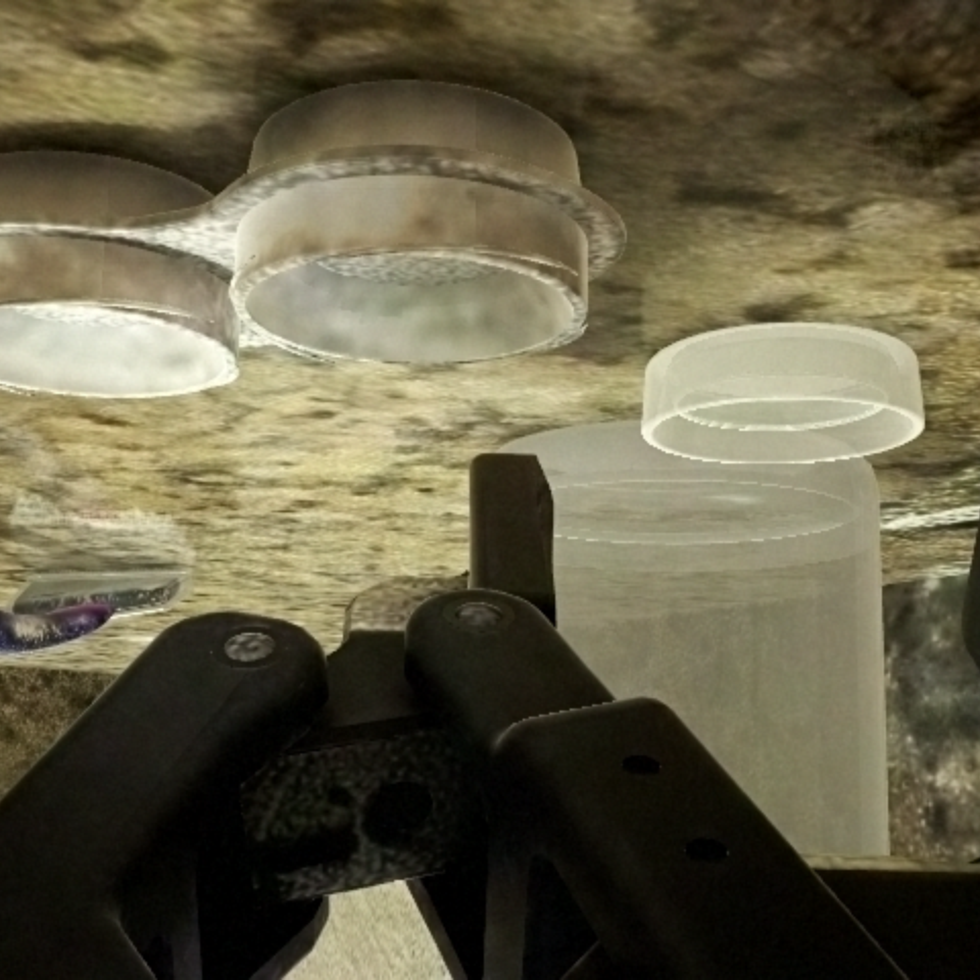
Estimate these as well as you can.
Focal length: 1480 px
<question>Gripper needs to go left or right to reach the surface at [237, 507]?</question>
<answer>Left.</answer>
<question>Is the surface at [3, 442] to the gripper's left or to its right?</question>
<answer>Left.</answer>
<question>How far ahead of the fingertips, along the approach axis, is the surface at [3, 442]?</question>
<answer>4.9 cm.</answer>
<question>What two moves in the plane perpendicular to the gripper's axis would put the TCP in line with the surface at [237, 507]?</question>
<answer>7.3 cm to the left / 3.6 cm down.</answer>
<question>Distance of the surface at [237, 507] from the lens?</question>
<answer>26.3 cm.</answer>
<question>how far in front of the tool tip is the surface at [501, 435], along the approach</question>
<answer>3.9 cm.</answer>
